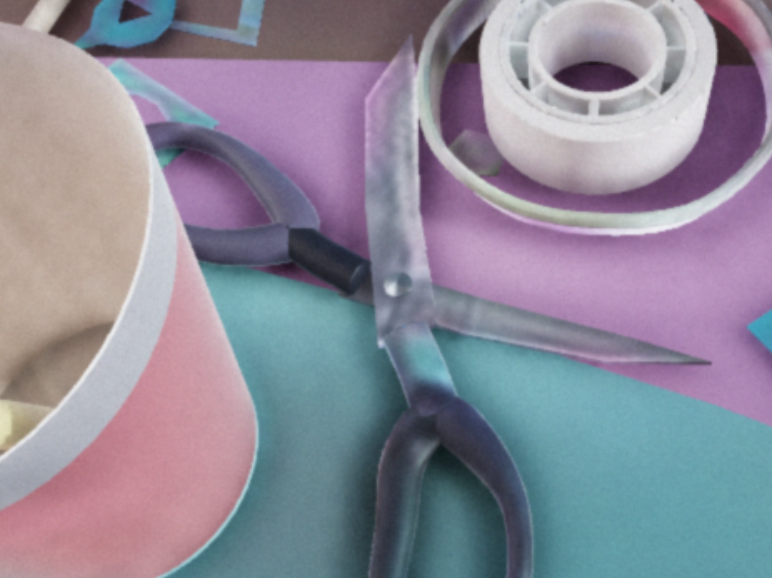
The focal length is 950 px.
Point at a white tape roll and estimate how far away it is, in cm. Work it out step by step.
Pixel: (619, 155)
Opposite edges: (481, 79), (713, 79)
Apparent size = 713 − 481 = 232 px
Actual size ≈ 5.0 cm
Depth = focal length × actual size / apparent size = 950 × 5.0 / 232 = 20.5 cm
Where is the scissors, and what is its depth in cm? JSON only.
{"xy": [412, 345], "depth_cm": 19.0}
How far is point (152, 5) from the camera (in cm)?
25.0
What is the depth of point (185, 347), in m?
0.134
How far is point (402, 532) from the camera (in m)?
0.174
